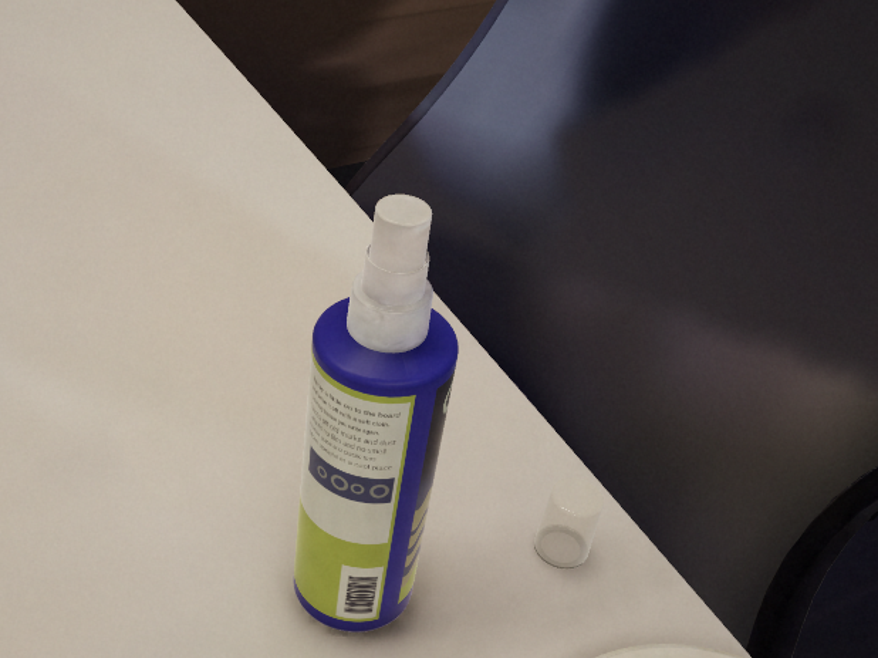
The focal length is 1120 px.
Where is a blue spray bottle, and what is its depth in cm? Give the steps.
Pixel: (365, 509)
Endpoints: (302, 458), (434, 476)
Size in pixels = √((434 - 302)² + (476 - 458)²) = 133 px
Real size ≈ 4.9 cm
Distance from the camera = focal length × real size / size in pixels = 1120 × 4.9 / 133 = 41.3 cm
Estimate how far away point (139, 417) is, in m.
0.539
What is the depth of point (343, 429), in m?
0.384
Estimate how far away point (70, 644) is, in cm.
44.2
